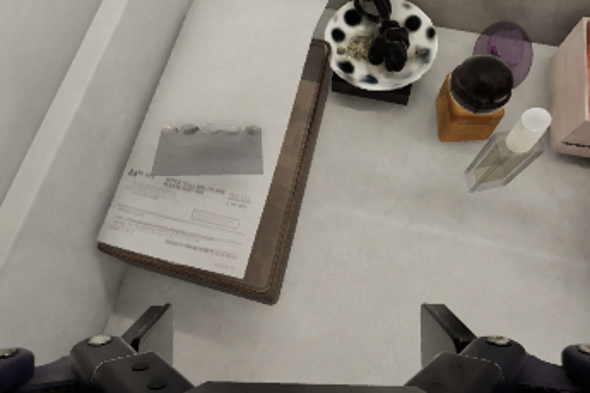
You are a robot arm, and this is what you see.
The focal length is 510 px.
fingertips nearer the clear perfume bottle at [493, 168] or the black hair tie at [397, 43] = clear perfume bottle
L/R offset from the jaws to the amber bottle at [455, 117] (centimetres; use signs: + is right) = 12.5
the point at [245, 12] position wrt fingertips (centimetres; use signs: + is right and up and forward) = -4.2, 17.7, 24.1
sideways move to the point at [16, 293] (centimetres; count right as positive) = -15.6
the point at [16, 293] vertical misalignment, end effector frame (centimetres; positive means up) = -1.8
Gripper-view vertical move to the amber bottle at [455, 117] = up
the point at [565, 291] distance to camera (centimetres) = 38.6
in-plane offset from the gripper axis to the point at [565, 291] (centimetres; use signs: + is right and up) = 20.4, -4.4
